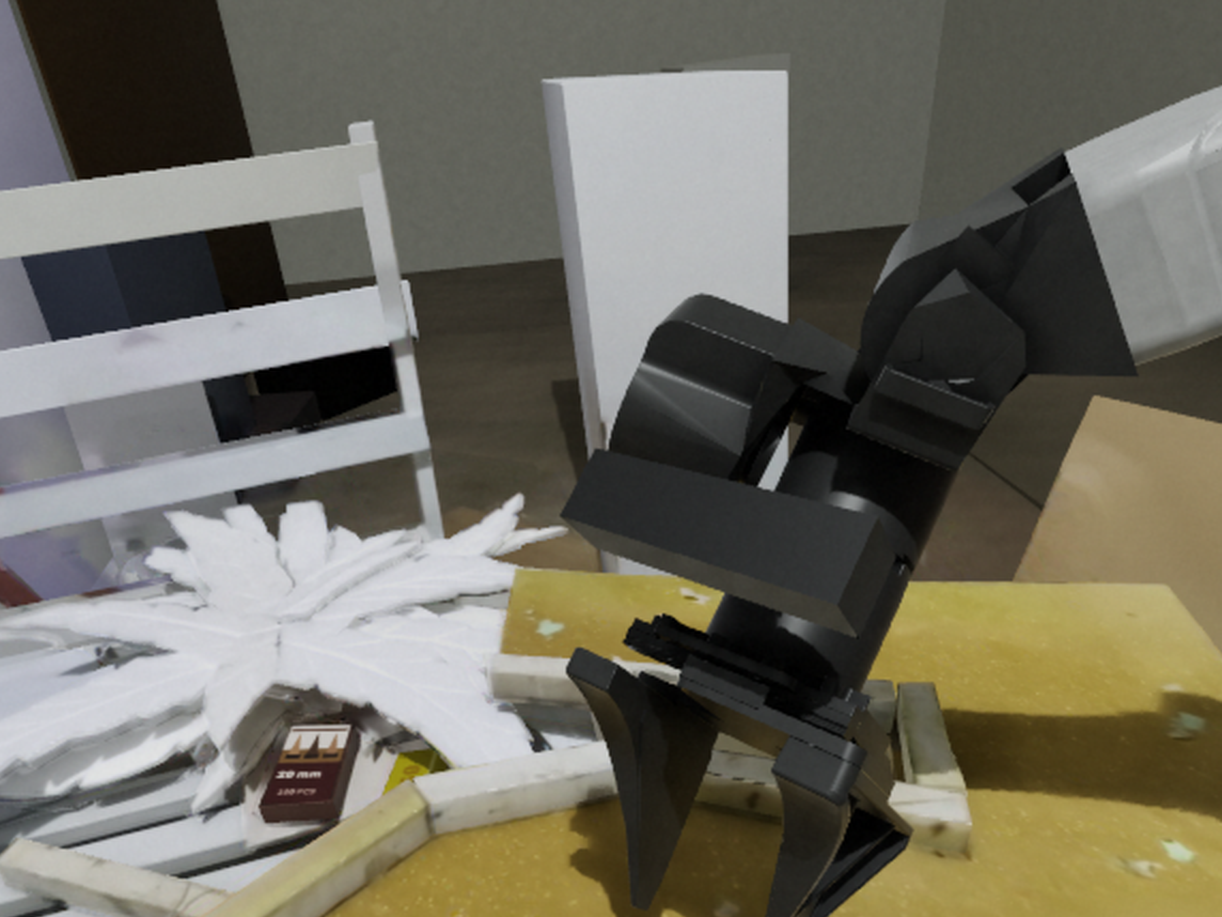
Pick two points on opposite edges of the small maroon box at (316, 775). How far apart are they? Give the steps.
True span ≈ 6.2 cm
Edge pixels: (276, 764), (348, 784)
Span in pixels = √((348 − 276)² + (784 − 764)²) = 75 px
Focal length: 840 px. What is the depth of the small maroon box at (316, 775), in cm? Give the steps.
Depth = focal length × true span / span in pixels = 840 × 6.2 / 75 = 69.4 cm
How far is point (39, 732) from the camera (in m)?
0.723
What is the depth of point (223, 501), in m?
1.949
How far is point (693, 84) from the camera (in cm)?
112.0
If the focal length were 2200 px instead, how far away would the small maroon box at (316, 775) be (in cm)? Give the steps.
Depth = focal length × true span / span in pixels = 2200 × 6.2 / 75 = 181.9 cm
